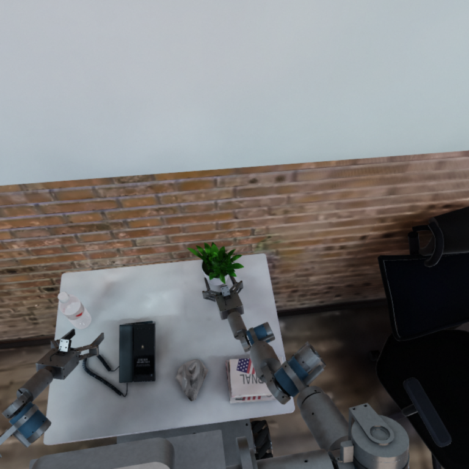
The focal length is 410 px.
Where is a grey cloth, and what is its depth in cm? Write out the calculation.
Location: (192, 370)
Edge pixels: (183, 391), (198, 359)
Size in the image = sqrt((198 - 183)^2 + (391 - 359)^2) = 35 px
Actual size: about 12.1 cm
Distance from the camera = focal length * actual size / size in the image = 410 * 12.1 / 35 = 141.7 cm
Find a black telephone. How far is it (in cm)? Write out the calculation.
Location: (146, 345)
Edge pixels: (139, 322), (146, 381)
Size in the image = sqrt((146 - 139)^2 + (381 - 322)^2) = 59 px
Actual size: about 19.6 cm
Distance from the camera = focal length * actual size / size in the image = 410 * 19.6 / 59 = 136.2 cm
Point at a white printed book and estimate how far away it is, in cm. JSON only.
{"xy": [234, 400], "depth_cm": 133.1}
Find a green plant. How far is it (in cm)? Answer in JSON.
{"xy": [222, 266], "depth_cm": 145.2}
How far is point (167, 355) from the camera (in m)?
1.437
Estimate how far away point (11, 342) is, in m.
2.139
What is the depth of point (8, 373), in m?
2.116
